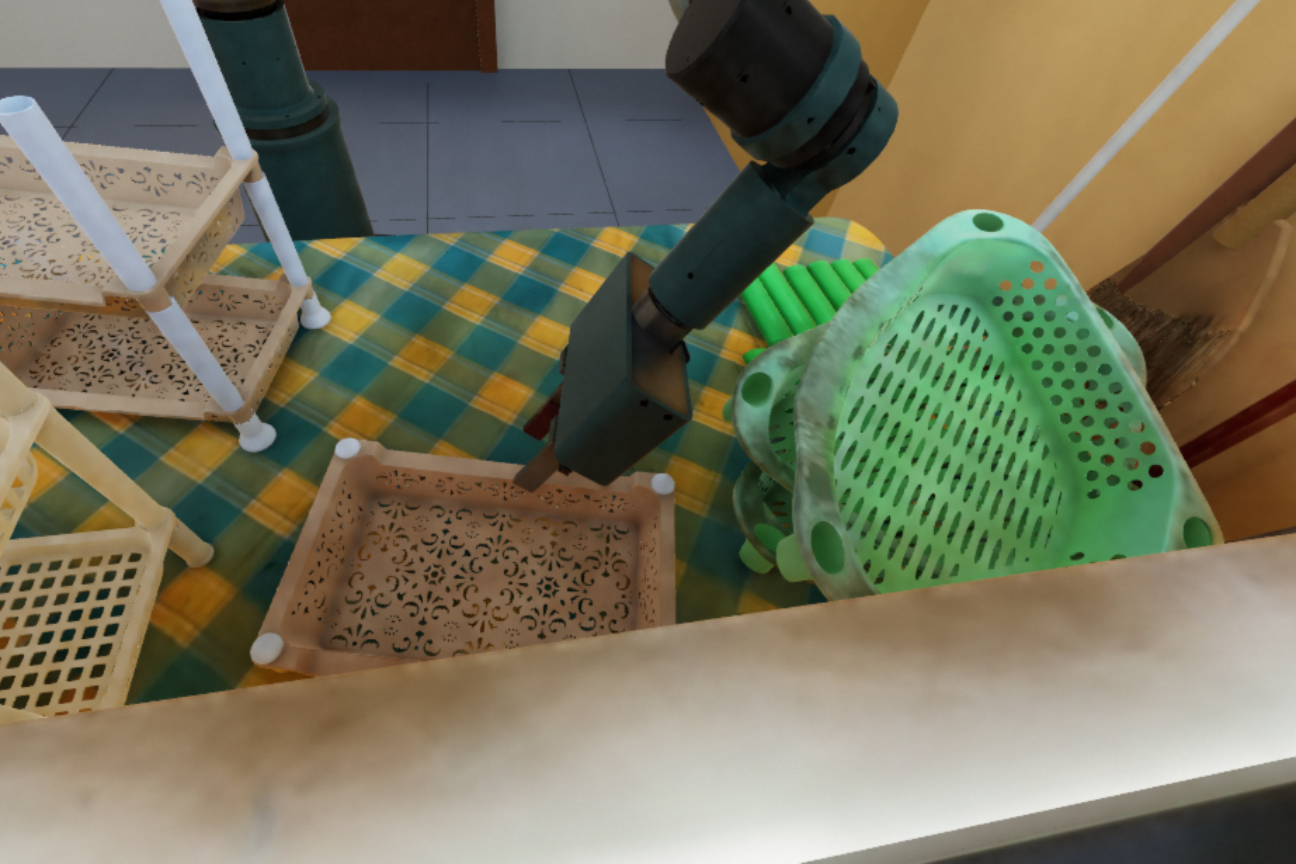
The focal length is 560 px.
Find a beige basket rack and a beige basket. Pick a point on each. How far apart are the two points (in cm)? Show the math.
Beige basket rack: pixel (45, 283), depth ≈ 36.6 cm
Beige basket: pixel (309, 638), depth ≈ 39.7 cm
Gap in the image plane ≈ 29.1 cm
Depth gap = 39.7 - 36.6 = 3.1 cm
Distance = √(gap in the image plane² + depth gap²) = √(29.1² + 3.1²) = 29.3 cm
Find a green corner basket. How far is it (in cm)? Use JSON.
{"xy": [823, 399], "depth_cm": 37.6}
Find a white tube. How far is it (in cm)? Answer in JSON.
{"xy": [77, 187], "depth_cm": 29.9}
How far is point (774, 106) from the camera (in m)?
0.24
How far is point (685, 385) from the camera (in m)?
0.33
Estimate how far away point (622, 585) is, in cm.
44.8
